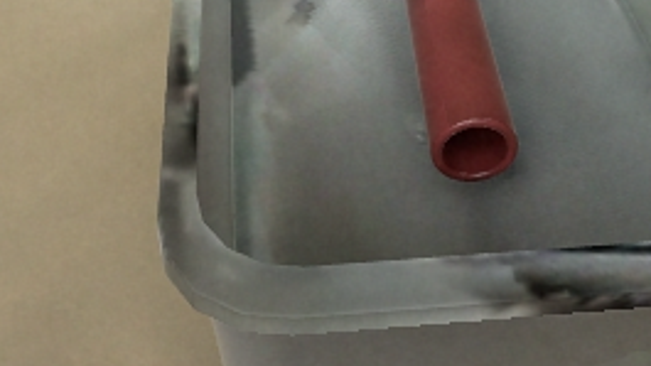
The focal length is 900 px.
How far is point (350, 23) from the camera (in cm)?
22.6
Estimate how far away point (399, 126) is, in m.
0.197
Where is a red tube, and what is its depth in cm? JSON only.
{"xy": [465, 55], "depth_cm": 18.9}
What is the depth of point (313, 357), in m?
0.120
